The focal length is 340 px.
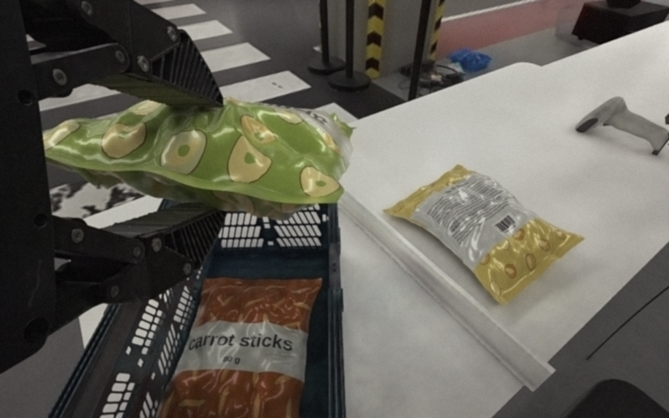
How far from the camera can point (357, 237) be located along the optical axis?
0.568 m

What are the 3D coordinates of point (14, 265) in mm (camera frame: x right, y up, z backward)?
(-62, -11, -66)

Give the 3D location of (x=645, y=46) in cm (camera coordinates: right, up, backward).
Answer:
(119.5, 62.3, -132.4)

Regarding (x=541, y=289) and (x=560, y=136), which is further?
(x=560, y=136)

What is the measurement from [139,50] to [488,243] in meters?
0.474

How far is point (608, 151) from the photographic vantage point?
29.15 inches

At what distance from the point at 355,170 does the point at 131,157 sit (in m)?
0.567

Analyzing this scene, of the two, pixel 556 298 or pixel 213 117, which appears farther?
pixel 556 298

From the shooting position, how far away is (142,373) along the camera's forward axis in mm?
330

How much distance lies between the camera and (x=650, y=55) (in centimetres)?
125.6

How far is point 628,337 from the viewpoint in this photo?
1.219 metres

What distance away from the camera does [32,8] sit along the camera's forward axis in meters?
0.089

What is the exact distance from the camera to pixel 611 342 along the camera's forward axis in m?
1.208

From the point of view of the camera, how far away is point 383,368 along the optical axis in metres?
0.414

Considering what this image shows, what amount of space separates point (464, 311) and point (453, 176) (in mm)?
260

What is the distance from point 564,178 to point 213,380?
69.8 centimetres
